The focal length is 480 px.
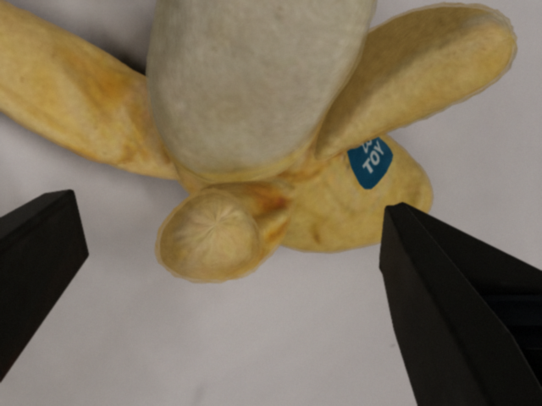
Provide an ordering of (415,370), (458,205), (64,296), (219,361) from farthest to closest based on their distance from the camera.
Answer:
(458,205), (219,361), (64,296), (415,370)

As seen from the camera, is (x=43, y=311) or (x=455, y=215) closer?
(x=43, y=311)

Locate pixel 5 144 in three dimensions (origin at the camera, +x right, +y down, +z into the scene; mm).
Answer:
(-66, -15, 120)

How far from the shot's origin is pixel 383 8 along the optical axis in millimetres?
149

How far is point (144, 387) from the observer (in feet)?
0.544

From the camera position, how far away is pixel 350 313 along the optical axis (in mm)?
195

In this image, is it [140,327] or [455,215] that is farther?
[455,215]

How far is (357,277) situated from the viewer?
18.9cm

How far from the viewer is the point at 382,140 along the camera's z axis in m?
0.128

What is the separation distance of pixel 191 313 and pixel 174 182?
0.048 m

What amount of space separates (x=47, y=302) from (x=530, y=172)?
20.4 centimetres

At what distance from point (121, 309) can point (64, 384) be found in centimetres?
3.1

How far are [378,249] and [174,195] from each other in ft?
0.281

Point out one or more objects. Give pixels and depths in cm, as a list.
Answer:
- plush banana [295,164]: 10.2 cm

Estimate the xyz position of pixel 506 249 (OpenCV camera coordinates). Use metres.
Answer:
(0.109, 0.022, 0.222)

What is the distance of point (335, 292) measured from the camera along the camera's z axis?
0.613 feet

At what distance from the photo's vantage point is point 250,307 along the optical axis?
0.564ft

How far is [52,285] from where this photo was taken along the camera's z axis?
0.069 meters
